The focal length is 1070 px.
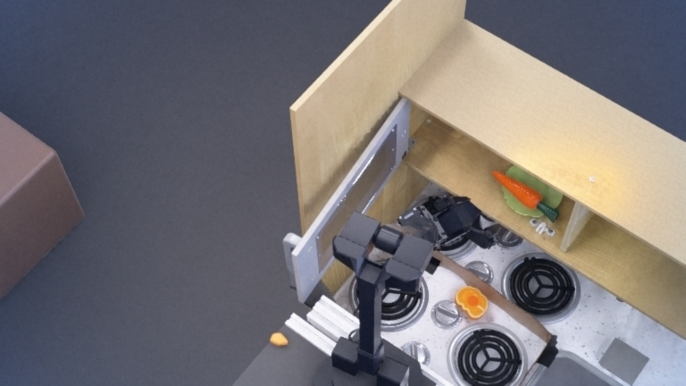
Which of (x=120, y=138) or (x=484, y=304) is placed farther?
(x=120, y=138)

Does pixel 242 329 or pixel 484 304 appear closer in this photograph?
pixel 484 304

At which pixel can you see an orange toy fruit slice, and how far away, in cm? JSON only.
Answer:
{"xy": [471, 305], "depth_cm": 183.1}

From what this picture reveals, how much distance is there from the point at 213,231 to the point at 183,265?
0.378ft

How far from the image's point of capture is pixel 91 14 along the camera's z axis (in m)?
2.996

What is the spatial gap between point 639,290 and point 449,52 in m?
0.455

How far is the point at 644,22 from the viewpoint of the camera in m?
2.954

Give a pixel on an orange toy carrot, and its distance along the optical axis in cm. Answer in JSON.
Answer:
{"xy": [511, 184], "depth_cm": 165.8}

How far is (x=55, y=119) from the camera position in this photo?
2816 millimetres

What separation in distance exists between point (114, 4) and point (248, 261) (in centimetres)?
91.3

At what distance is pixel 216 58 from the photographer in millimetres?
2911

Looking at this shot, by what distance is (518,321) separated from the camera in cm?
182.5

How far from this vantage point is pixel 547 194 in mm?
1676

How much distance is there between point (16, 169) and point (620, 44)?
161.8 centimetres

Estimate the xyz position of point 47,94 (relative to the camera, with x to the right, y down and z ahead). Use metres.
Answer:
(-0.790, -0.264, 2.858)

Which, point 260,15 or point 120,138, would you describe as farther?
point 260,15

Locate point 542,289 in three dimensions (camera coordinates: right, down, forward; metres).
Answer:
(0.348, 0.167, 1.862)

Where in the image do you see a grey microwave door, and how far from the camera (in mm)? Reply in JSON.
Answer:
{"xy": [338, 211], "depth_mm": 1521}

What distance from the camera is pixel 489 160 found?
67.44 inches

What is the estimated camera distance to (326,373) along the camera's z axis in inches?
59.43
